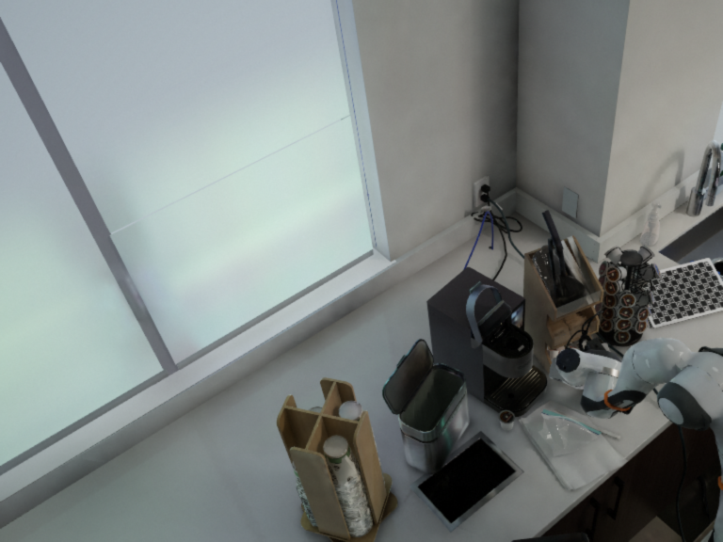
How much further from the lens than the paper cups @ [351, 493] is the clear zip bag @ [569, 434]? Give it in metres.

0.31 meters farther.

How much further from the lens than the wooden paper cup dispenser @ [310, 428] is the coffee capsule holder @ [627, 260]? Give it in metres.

0.34 meters farther.

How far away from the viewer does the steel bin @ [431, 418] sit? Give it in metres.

Depth: 2.21 meters.

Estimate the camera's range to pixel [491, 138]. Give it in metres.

About 2.62 meters from the camera.

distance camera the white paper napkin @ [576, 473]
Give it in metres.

That's 2.04 meters.

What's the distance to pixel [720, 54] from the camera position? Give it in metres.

Looks like 2.42 meters.

